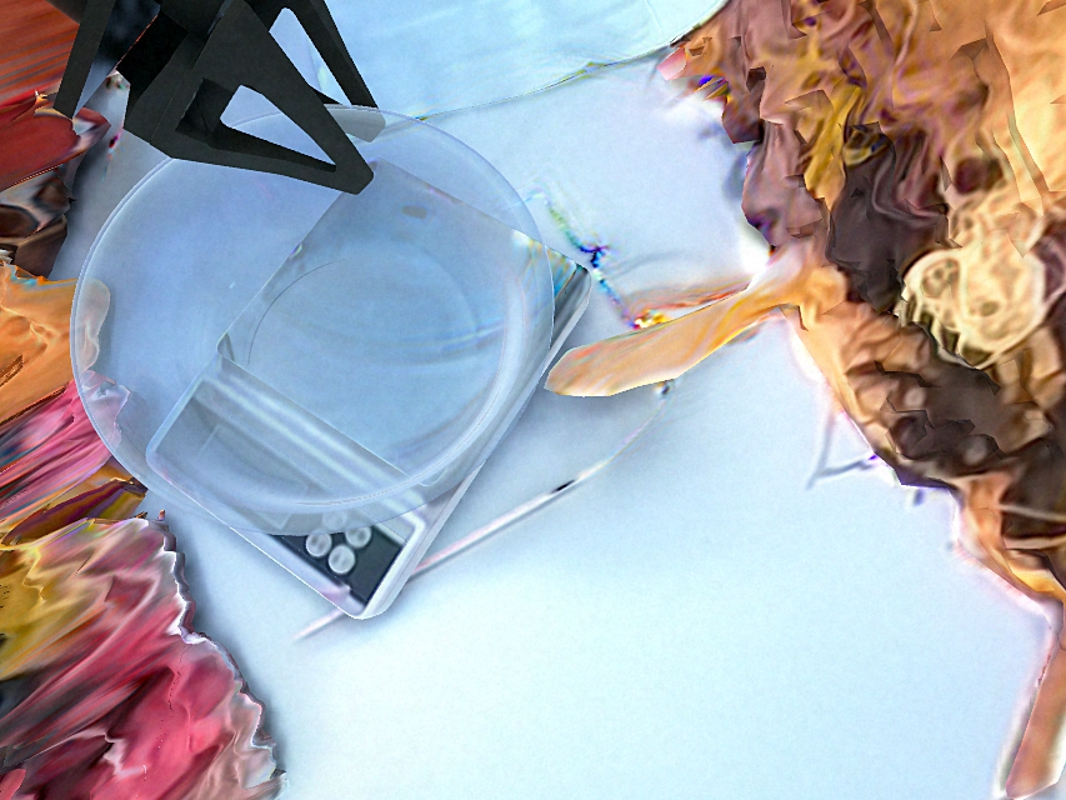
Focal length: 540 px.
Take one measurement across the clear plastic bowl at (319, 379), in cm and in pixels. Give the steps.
Real size ≈ 19.7 cm
Opposite edges: (82, 404), (545, 249)
Size in pixels = √((545 − 82)² + (404 − 249)²) = 488 px
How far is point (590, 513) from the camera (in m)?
0.29
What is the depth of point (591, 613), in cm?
27.9
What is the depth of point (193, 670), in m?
0.26
